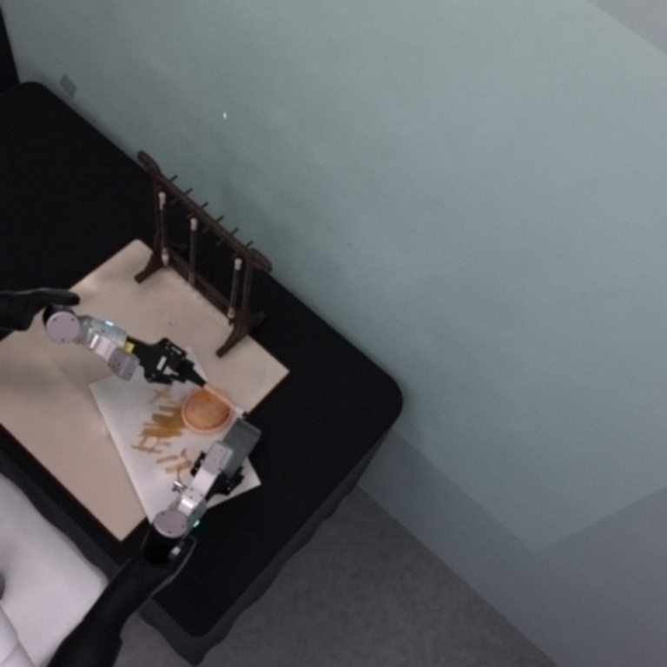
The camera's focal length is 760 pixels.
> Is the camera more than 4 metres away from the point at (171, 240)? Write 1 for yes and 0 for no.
0
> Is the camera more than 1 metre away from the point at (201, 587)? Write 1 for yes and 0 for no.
1
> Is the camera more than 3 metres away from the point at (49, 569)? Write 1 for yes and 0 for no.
0
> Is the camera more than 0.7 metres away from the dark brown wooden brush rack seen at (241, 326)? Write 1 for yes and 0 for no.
1
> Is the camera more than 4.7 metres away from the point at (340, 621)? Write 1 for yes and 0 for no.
0
